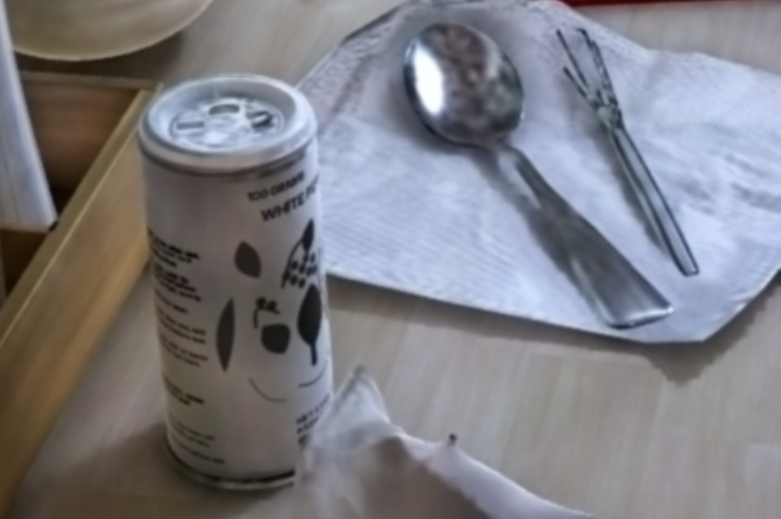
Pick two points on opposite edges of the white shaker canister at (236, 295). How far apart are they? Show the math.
True size ≈ 12.1 cm
Edges: (223, 74), (249, 488)
Apparent size = √((249 - 223)² + (488 - 74)²) = 415 px
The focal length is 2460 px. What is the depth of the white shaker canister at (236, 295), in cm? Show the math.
Distance = focal length · true size / apparent size = 2460 · 12.1 / 415 = 71.7 cm
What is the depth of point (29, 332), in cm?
73.0
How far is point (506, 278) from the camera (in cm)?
80.2
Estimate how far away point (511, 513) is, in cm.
61.4
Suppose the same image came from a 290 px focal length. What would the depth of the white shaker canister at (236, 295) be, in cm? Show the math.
Distance = focal length · true size / apparent size = 290 · 12.1 / 415 = 8.5 cm
